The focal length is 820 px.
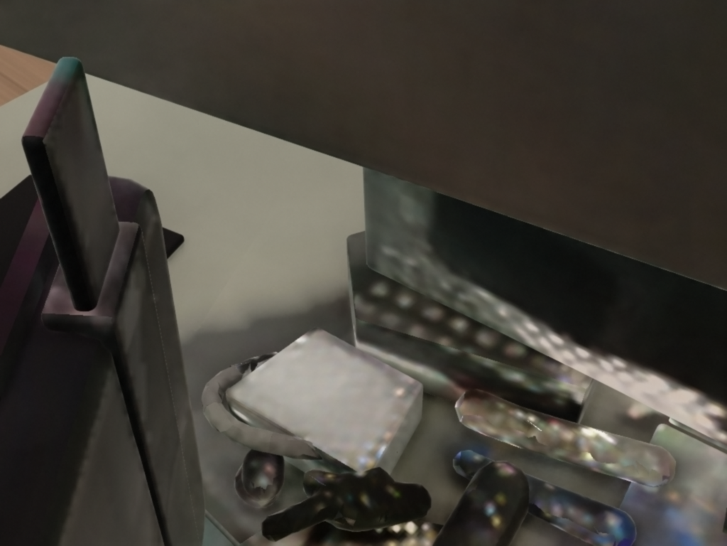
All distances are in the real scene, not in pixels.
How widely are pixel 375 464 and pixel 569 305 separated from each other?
139mm

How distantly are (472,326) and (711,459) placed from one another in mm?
165

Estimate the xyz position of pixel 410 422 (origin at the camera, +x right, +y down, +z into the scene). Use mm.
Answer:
(29, 91, 500)

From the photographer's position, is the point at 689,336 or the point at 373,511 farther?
the point at 373,511

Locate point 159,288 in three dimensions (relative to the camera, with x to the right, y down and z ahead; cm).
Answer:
(-5.8, 0.5, 23.4)

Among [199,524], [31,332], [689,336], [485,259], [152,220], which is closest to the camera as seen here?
[31,332]

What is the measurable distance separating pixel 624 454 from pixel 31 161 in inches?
15.97

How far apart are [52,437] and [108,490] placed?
0.032 meters

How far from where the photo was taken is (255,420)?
491mm

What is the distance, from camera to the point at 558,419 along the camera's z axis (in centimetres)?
48.9

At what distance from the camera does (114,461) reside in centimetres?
19.4

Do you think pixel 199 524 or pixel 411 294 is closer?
pixel 199 524

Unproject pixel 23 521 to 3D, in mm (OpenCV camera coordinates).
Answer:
(-63, 46, 152)

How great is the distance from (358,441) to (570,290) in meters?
0.149

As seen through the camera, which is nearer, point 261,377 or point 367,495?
point 367,495

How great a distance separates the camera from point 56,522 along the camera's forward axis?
0.157 m

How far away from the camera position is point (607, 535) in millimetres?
442

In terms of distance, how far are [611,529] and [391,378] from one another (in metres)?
0.150

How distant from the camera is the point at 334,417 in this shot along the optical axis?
0.480 meters

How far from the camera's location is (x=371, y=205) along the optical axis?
1.543 ft

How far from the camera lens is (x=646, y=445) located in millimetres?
476

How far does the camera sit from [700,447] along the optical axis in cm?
50.0

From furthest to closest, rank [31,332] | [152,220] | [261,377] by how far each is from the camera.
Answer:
[261,377], [152,220], [31,332]
